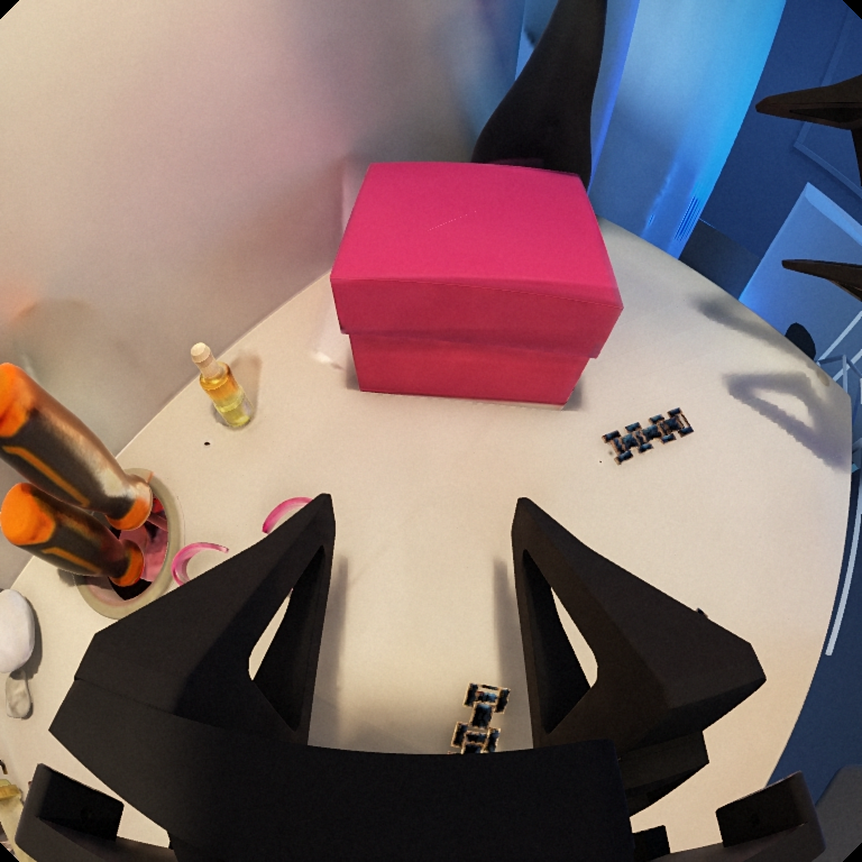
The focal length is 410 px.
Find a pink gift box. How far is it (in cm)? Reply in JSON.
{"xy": [436, 379], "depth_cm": 18.2}
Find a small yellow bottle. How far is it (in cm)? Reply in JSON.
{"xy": [228, 396], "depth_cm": 16.5}
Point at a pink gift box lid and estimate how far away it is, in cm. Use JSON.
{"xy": [465, 274], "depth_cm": 13.2}
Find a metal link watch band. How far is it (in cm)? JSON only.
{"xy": [470, 737], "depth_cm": 12.2}
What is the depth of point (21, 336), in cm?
9.9
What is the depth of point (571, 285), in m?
0.132
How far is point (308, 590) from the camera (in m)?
0.095
